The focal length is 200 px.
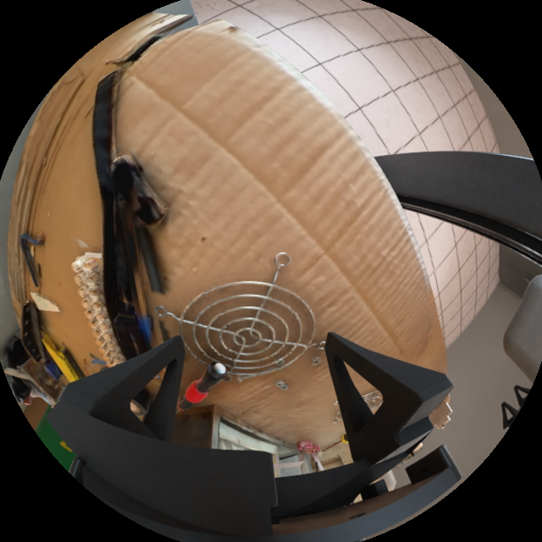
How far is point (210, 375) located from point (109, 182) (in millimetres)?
127

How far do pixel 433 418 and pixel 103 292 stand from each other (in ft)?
2.683

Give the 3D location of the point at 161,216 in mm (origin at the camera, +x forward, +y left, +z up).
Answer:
(80, 51, 26)

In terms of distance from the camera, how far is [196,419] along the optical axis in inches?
5.81

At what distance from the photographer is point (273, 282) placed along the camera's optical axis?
4.01 inches

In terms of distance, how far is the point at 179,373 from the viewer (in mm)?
94

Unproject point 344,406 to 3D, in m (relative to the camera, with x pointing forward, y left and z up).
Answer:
(0.083, -0.039, -0.072)

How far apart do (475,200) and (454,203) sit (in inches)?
1.59

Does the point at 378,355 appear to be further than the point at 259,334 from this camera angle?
No

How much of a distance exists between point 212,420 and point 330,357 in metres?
0.132

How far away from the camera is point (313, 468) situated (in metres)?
0.282

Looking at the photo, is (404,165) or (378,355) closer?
(378,355)

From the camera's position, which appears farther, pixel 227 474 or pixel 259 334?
pixel 259 334

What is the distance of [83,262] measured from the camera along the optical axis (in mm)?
79

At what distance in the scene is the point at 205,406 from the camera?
16.0cm

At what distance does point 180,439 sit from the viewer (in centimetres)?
12.8

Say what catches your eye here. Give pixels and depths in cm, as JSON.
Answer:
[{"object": "terminal strip", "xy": [90, 284], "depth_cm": 8.0}, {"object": "black cable", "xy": [125, 226], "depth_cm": 7.8}, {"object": "wire fan guard", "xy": [209, 327], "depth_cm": 10.9}]

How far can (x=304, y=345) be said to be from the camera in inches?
4.92
